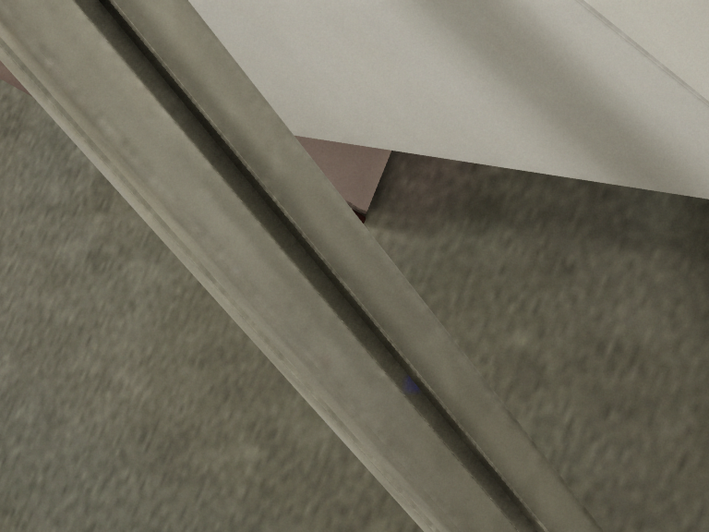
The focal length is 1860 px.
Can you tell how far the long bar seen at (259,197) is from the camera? 0.549 m
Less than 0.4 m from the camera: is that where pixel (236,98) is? no
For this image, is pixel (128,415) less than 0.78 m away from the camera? no
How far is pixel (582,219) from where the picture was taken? 1.101 m
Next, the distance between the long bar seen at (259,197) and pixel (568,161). 0.376 m
